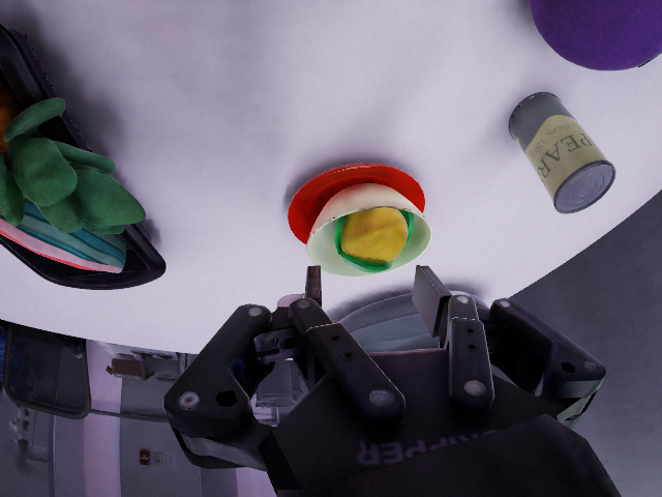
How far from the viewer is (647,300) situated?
489 millimetres

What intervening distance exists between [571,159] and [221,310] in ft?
1.25

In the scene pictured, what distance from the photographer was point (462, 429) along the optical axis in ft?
0.22

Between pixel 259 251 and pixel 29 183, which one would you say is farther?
pixel 259 251

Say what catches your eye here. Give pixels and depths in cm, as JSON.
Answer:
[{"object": "toy corn", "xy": [372, 240], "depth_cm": 16.7}, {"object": "toy can", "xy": [549, 147], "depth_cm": 13.7}, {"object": "pineapple toy", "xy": [63, 196], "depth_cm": 9.7}]

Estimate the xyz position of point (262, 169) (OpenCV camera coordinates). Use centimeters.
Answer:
(-4.3, -4.9, 19.2)

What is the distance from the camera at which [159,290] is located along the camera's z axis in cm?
32.3

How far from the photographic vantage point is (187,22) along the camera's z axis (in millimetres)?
107

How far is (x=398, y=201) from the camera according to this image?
17.7cm

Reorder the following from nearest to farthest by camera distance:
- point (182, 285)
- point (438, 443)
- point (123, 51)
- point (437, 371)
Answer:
1. point (438, 443)
2. point (437, 371)
3. point (123, 51)
4. point (182, 285)

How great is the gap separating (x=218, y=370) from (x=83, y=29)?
0.16m

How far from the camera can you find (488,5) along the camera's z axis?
0.11m

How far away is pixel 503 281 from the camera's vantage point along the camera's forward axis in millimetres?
389

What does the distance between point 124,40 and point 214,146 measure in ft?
0.27

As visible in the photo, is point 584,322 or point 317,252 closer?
point 317,252

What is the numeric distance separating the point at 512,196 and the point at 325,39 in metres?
0.20

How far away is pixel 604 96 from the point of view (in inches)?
5.67

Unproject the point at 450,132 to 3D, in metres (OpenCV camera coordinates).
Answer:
(0.073, -0.071, 0.177)
